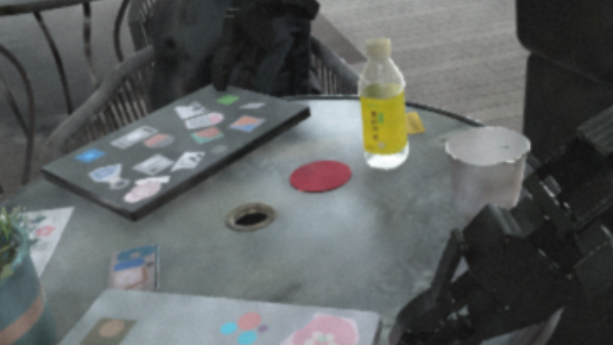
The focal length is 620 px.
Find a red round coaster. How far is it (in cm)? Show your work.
Position in the image: (321, 171)
Edges: (290, 176), (350, 176)
Apparent size = 350 - 290 = 60 px
Actual size ≈ 8.6 cm
Distance from the camera = focal length * actual size / apparent size = 620 * 8.6 / 60 = 88.9 cm
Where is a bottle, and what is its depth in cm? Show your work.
Position in the image: (375, 120)
Edges: (380, 59), (385, 170)
Apparent size = sqrt((385 - 380)^2 + (170 - 59)^2) = 111 px
Actual size ≈ 14.9 cm
Distance from the camera = focal length * actual size / apparent size = 620 * 14.9 / 111 = 83.2 cm
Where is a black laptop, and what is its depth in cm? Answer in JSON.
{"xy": [159, 163], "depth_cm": 88.7}
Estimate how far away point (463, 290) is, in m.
0.477
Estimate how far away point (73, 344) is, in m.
0.593
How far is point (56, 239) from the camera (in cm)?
79.5
